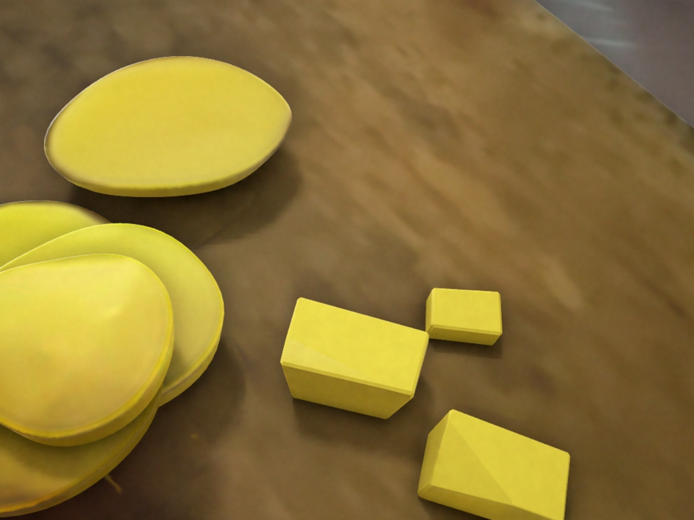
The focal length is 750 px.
Input: For the spot at pixel (278, 120) and the potato chunk at (470, 478), how much farther from the camera is the first? Reply in plain English.
Output: Estimated 39 mm.
Input: Depth estimate for the spot at pixel (15, 87), please. Reply in plain English.
Output: Roughly 209 mm from the viewpoint.
Input: So how far away from us is the yellow potato slice at (162, 99) in this picture? Reply in plain English.
Output: About 190 mm.
Input: From the viewpoint of this shot, is the spot at pixel (83, 267) under 300 mm away? Return a boolean.
Output: True
Input: Is the distance from the camera to the spot at pixel (118, 497) greater than the distance to the spot at pixel (181, 126)? Return a boolean.
Output: False
